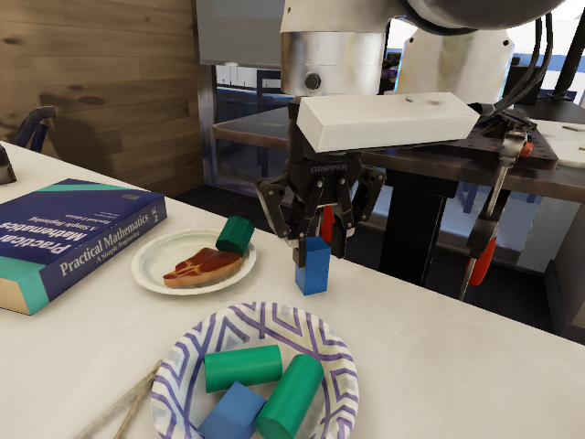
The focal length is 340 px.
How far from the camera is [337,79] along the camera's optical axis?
260 mm

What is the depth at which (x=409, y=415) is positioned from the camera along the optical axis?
0.264m

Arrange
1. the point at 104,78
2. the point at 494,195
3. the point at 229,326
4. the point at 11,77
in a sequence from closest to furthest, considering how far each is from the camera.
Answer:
1. the point at 229,326
2. the point at 494,195
3. the point at 11,77
4. the point at 104,78

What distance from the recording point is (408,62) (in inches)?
19.76

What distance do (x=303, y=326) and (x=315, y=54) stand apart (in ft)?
0.738

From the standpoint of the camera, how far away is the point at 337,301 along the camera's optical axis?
1.252 ft

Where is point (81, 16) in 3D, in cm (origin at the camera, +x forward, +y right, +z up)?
(164.8, -102.9, 98.9)

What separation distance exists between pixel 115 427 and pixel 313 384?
0.147 meters

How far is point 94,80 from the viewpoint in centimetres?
177.7

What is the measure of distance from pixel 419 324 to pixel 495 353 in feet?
0.236

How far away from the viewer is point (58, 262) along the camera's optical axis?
1.184ft

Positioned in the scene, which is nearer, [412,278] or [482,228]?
[482,228]

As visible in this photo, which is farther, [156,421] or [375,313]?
[375,313]

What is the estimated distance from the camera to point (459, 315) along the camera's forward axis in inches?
14.58

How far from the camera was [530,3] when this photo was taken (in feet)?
0.559

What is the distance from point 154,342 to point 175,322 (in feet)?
0.096

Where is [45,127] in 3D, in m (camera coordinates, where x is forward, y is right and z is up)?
(1.340, -0.982, 0.365)
